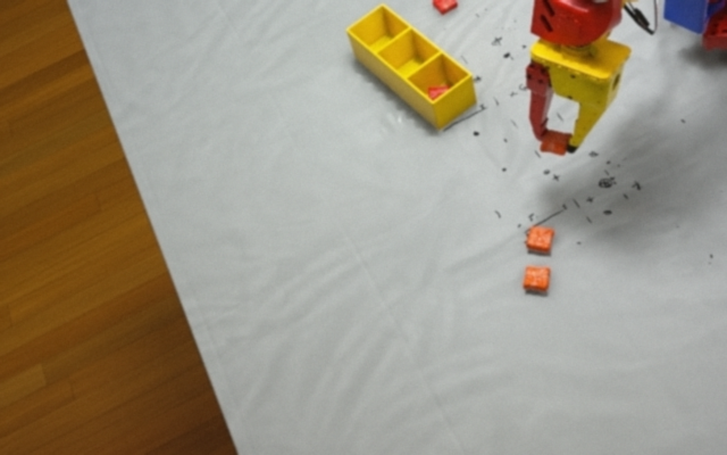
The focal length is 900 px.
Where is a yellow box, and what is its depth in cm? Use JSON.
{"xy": [402, 51], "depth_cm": 91.3}
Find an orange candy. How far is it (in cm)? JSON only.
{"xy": [557, 146], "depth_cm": 75.8}
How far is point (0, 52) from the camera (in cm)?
229.1
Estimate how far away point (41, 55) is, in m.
2.250
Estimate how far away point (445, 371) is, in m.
0.737
